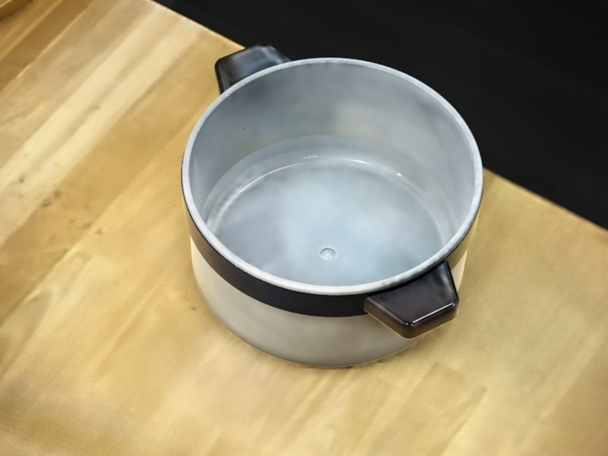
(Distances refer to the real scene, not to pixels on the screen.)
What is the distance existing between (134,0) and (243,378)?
223mm

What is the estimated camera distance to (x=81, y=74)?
0.93 m

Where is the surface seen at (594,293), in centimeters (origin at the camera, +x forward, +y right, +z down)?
(85.6, 12.5, 2.8)

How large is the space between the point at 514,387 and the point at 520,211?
0.09 m

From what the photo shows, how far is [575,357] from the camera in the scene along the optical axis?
0.83 m

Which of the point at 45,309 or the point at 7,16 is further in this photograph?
the point at 7,16

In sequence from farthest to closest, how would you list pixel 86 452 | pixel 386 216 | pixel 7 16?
pixel 7 16
pixel 386 216
pixel 86 452

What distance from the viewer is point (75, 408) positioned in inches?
32.03

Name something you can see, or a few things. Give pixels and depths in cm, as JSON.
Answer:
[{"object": "grey pot", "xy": [336, 154], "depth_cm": 89.3}]

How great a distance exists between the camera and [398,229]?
0.87 m

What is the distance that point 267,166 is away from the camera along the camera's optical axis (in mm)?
889

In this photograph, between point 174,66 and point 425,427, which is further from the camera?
point 174,66

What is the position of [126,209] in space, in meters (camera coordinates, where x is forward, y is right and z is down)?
(0.877, -0.079, -0.008)

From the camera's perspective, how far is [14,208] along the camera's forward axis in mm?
876

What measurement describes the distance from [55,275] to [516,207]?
206 mm

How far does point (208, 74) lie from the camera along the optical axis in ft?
3.04

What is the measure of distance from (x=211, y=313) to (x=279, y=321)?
1.94 inches

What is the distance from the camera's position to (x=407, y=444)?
2.648 feet
